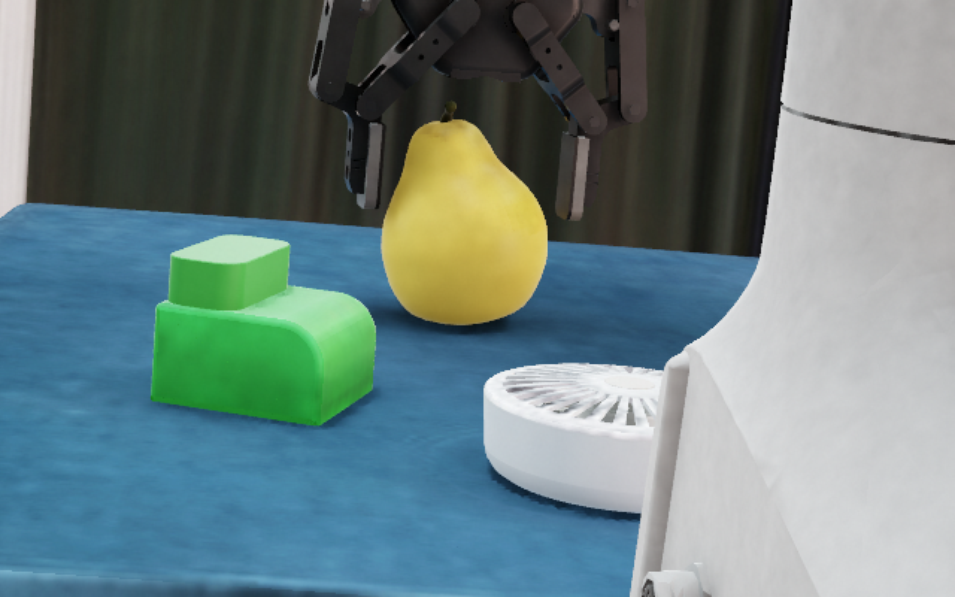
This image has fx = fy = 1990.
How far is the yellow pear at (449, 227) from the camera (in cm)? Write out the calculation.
True span ≈ 7.8 cm
Edges: (403, 172), (517, 309)
Span in pixels = √((517 - 403)² + (309 - 172)²) = 178 px
Depth = focal length × true span / span in pixels = 1990 × 7.8 / 178 = 87.2 cm
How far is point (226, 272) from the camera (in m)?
0.688
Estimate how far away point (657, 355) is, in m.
0.849
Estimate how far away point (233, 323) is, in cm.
68.7
